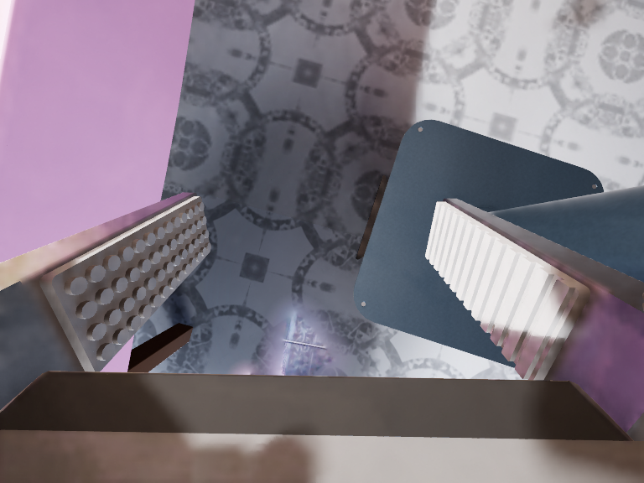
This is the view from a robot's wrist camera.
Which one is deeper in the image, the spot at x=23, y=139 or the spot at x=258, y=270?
The spot at x=258, y=270
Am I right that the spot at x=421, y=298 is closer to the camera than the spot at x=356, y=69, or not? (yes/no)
Yes
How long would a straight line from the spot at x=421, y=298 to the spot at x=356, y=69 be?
80.3 cm
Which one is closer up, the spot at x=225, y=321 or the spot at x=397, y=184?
The spot at x=397, y=184
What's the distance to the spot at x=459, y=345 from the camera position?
62.8 cm
